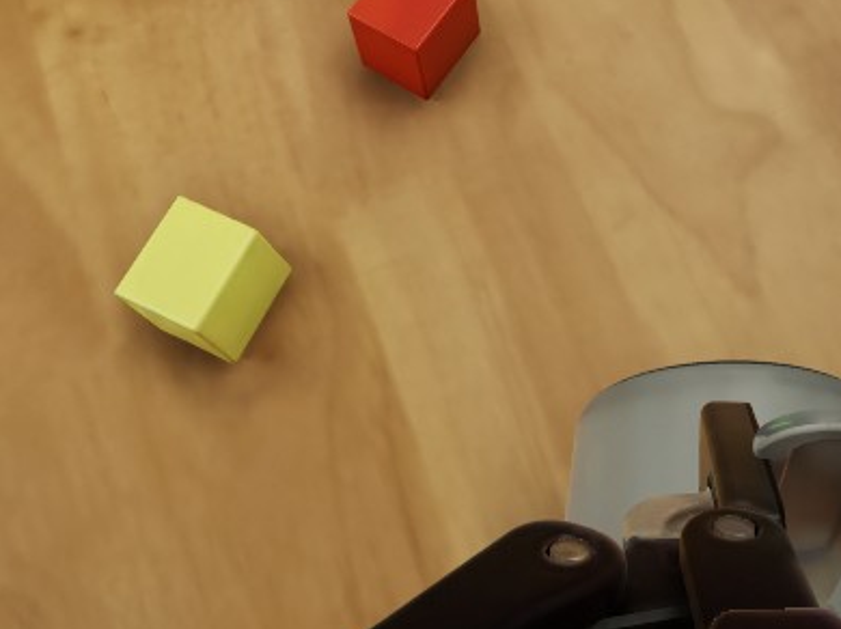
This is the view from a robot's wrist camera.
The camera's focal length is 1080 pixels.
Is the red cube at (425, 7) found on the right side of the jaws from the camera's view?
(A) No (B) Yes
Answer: (A) No
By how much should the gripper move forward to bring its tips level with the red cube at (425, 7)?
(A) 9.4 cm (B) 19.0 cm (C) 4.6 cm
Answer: (B) 19.0 cm
